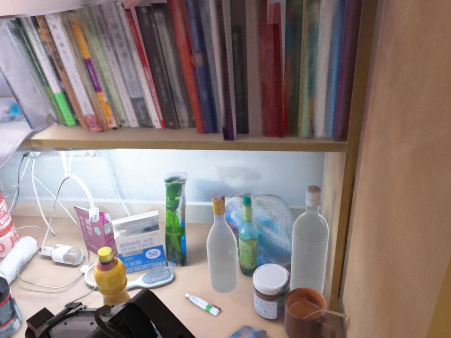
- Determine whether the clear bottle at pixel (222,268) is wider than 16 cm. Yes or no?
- No
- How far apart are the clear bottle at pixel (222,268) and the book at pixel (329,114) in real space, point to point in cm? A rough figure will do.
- 48 cm
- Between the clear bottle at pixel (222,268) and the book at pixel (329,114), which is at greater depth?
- The clear bottle
